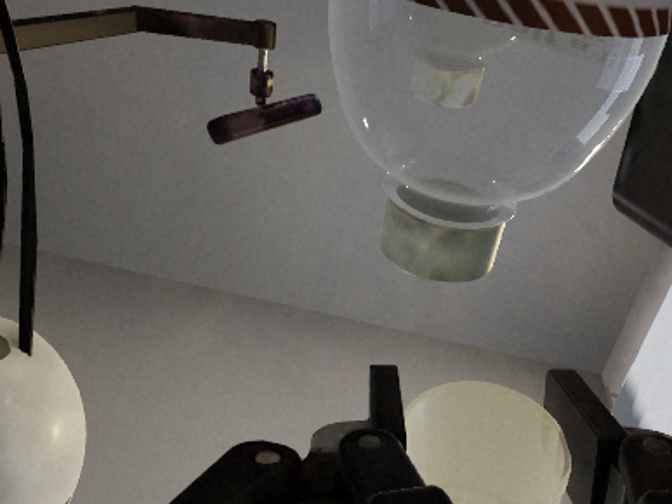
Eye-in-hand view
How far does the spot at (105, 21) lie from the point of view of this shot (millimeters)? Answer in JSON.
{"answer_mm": 699}
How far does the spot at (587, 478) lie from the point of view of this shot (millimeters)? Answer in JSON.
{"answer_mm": 131}
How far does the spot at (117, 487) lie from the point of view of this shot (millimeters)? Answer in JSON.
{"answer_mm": 1917}
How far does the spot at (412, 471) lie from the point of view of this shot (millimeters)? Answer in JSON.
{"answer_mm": 108}
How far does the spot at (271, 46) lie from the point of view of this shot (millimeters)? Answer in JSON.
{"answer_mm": 759}
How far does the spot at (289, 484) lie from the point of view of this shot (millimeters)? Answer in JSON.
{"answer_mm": 109}
